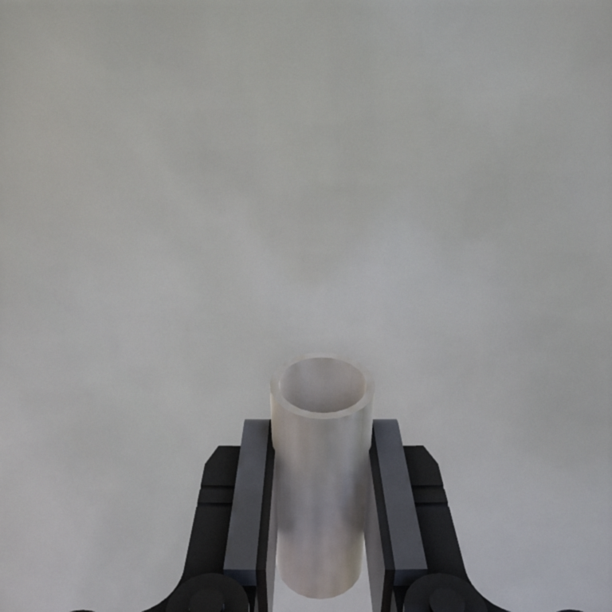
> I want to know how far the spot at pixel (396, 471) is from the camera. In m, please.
0.118 m
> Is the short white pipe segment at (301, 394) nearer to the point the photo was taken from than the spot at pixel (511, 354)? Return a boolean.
True
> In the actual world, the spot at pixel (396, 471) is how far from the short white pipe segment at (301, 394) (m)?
0.024 m
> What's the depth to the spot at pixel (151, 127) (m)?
0.157 m
